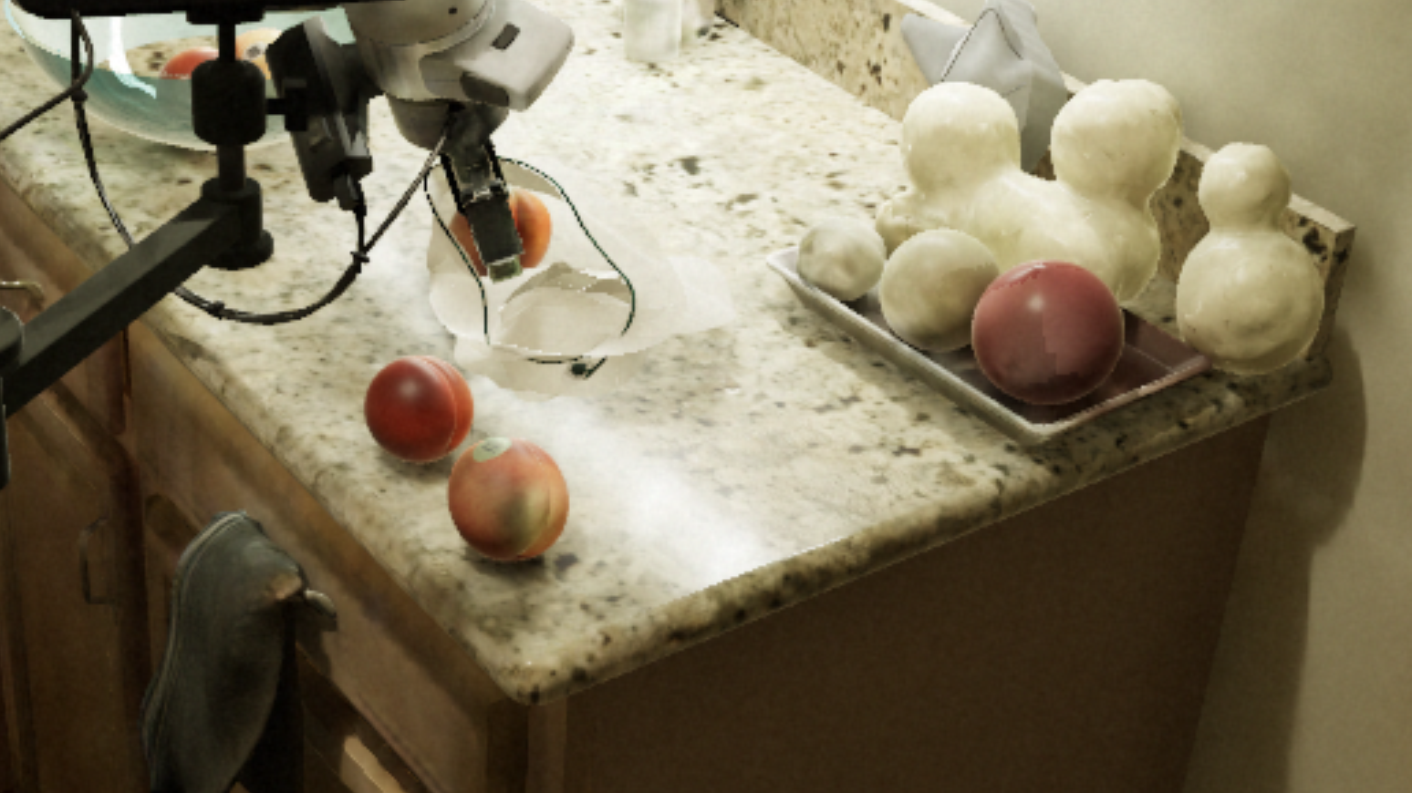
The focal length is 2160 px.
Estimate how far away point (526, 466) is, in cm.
118.5
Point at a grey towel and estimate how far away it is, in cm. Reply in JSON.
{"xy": [217, 657], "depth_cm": 135.6}
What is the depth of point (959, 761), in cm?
151.2
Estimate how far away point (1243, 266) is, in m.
1.43
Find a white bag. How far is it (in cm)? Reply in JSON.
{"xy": [570, 293], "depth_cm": 136.3}
